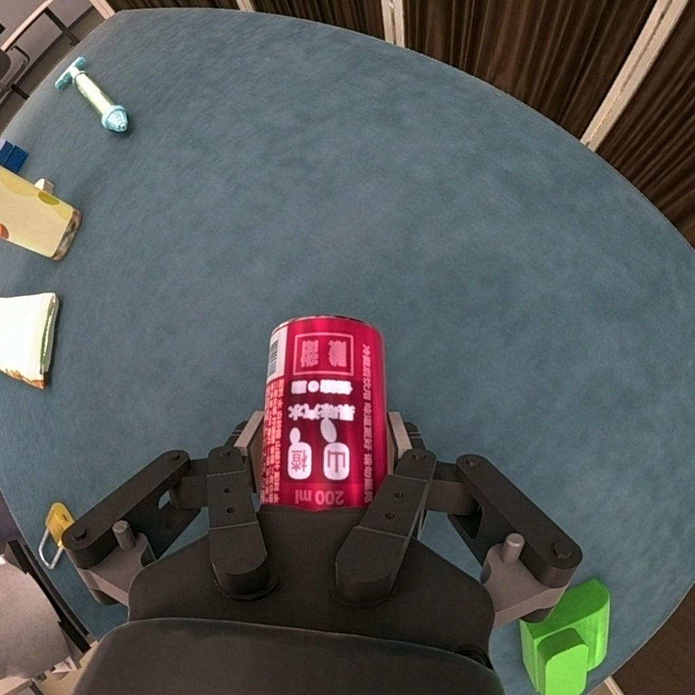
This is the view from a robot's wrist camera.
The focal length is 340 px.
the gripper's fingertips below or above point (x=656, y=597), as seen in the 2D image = above
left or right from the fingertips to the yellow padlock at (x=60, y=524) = left
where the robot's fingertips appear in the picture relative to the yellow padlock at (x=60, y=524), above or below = above
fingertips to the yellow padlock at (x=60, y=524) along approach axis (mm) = 28
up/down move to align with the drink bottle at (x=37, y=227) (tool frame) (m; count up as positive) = 0.136
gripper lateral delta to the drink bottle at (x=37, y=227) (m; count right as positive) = -0.290
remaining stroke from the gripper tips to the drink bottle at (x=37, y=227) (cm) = 10.0
